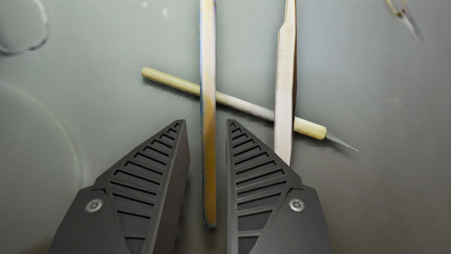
Q: How far must I translate sideways so my jaws align with the cream precision knife at (154,73)? [centimetres]
A: 2.9 left
Q: What distance lies between the iridescent tweezers at (210,41) and the tips of the gripper? [centimetres] Digits only.
A: 5.6
Q: Can you tell me the distance from the gripper's fingers to the spot at pixel (45,42)? [centimetres] Digits only.
A: 10.4
Q: Looking at the image, does the spot at pixel (402,109) sit to the right of the end effector? (yes/no)
A: yes
Q: Please report the left/right offset of the spot at pixel (239,1) from the gripper. [centimetres]
A: 1.7 right
Q: What distance separates the cream precision knife at (154,73) from the camera? [centimetres] Digits only.
A: 12.7
Q: By how much should the gripper move forward to bring its tips level with the spot at pixel (402,109)? [centimetres] Digits only.
A: 3.9
